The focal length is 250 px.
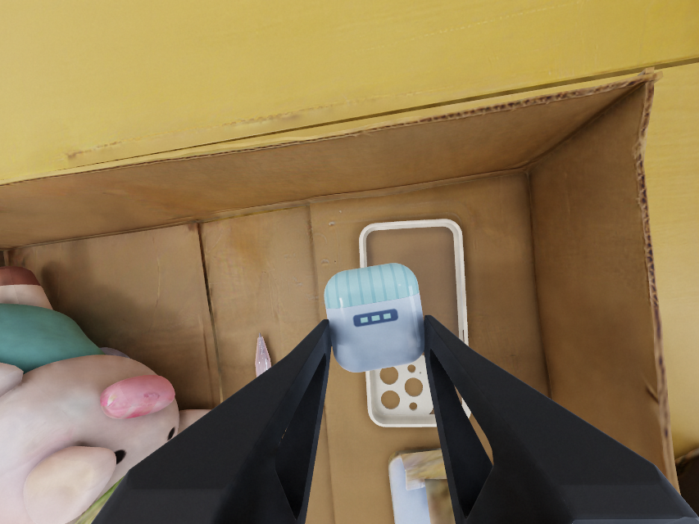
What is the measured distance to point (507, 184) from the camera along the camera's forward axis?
6.80 inches

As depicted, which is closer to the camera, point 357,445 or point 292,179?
point 292,179

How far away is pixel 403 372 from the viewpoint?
0.184 m

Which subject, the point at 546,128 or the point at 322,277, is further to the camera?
the point at 322,277

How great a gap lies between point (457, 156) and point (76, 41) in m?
0.350

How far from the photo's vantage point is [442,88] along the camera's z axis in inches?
7.55

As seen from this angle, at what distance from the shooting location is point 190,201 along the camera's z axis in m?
0.179

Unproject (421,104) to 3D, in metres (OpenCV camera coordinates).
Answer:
(0.062, -0.128, 0.195)

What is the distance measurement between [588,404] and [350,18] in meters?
0.327

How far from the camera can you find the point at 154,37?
234mm

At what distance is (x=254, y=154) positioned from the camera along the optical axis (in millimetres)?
129

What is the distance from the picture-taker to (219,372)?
212mm

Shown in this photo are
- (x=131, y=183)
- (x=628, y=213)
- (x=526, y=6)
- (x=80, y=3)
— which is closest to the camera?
(x=628, y=213)

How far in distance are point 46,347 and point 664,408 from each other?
0.336 metres

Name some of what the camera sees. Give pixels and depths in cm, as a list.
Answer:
- earbud case (383, 333): 10.3 cm

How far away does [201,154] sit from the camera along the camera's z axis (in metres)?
0.127

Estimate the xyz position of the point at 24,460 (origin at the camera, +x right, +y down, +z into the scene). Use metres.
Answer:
(-0.153, 0.096, 0.135)

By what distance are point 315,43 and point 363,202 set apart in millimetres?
143
